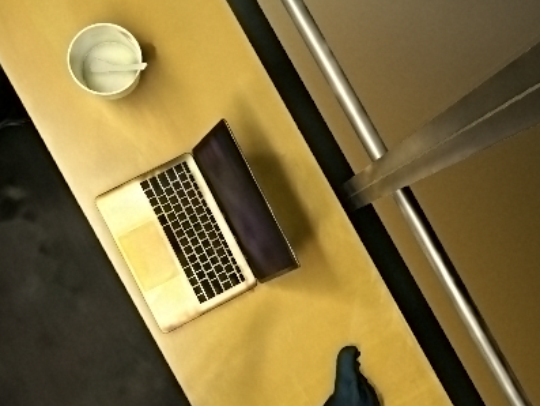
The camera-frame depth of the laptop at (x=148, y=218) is 1.75 metres.
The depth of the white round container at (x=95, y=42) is 1.77 metres.
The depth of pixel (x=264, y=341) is 1.76 metres.
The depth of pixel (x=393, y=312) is 1.78 metres.
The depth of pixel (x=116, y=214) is 1.75 metres.
